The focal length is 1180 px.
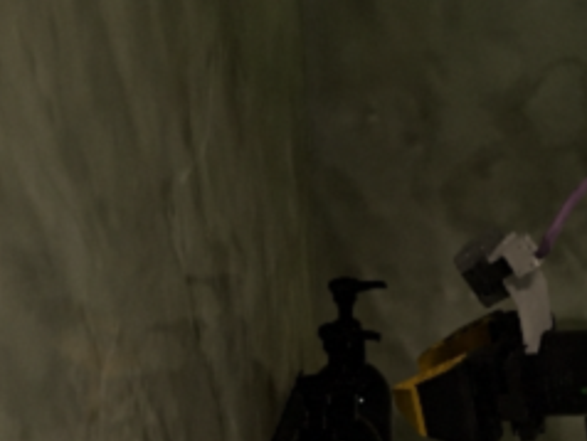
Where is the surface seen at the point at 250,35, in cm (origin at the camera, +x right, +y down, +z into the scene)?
(-2.6, -11.5, 74.7)

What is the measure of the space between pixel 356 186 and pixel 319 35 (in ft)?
0.416

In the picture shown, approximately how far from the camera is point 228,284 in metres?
0.699

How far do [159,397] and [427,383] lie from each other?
0.764 ft

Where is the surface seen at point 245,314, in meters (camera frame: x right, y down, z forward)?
(-0.030, 0.059, 0.745)

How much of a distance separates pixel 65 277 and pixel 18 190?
52 mm

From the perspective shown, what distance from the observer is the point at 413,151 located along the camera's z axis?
3.145ft

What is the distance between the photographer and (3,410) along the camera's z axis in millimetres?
395

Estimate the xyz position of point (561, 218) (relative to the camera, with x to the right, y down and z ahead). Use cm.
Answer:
(16.6, -0.2, 72.0)

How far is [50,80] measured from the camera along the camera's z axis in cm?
43.2

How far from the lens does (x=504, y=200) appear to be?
0.958 metres

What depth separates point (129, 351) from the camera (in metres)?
0.522

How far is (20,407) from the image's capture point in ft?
1.340

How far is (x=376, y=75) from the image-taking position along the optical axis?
94.4cm

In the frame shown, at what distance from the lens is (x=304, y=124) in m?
0.943

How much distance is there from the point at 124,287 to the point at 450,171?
0.492 m
